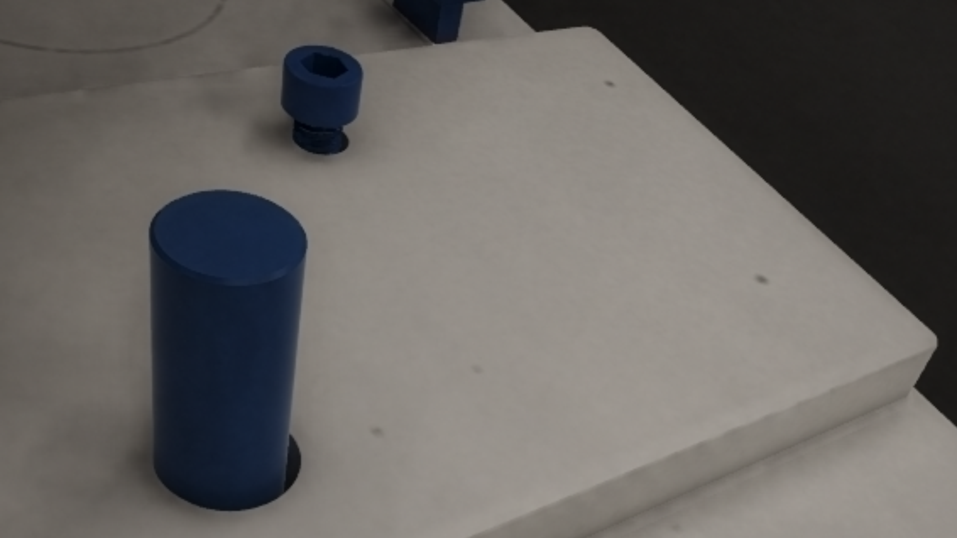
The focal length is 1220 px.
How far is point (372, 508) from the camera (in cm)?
15.2
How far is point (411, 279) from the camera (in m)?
0.185
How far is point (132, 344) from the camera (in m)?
0.161
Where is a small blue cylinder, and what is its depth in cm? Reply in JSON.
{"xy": [323, 98], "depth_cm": 19.2}
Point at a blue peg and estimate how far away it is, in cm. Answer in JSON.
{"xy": [234, 288], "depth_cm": 12.3}
